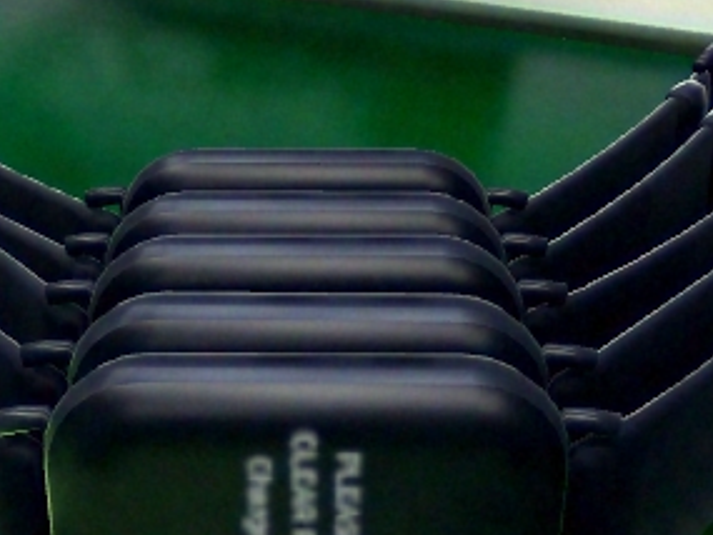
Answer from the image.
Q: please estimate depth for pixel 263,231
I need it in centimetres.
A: 11.3 cm
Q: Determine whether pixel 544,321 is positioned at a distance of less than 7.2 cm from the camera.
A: nope
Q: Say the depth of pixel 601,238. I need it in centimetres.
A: 13.3 cm
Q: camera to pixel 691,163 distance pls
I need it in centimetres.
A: 15.4 cm
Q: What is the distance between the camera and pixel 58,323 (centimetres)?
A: 10.9 cm
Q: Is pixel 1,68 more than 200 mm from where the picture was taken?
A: yep
